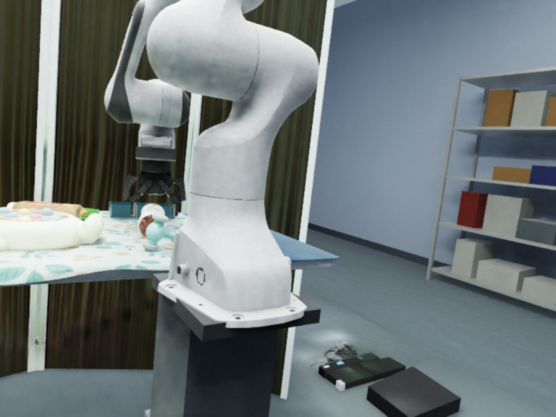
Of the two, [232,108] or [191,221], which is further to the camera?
[232,108]

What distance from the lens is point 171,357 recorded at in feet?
1.954

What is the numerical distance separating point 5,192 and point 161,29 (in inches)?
50.78

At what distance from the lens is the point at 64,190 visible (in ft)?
5.155

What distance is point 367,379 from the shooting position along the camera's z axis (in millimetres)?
1804

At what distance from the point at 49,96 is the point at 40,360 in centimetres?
102.9

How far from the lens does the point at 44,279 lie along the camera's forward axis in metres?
0.647

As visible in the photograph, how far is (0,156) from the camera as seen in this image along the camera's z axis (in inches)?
56.81

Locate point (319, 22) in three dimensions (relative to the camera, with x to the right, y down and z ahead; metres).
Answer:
(0.148, -0.662, 1.466)

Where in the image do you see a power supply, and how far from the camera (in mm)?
[337,365], 1864 mm

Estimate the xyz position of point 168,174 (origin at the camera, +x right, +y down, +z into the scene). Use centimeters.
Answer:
(-27.3, -8.4, 102.3)

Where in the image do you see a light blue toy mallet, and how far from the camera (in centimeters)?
(152, 235), 82.6 centimeters

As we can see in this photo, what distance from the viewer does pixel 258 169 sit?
575 millimetres

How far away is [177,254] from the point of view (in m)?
0.590

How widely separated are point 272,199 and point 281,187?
0.058 metres

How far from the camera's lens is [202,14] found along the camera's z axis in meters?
0.510

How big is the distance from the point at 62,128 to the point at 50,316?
735mm

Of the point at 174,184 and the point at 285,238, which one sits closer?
the point at 285,238

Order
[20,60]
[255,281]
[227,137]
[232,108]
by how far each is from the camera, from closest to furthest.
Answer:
[255,281], [227,137], [232,108], [20,60]
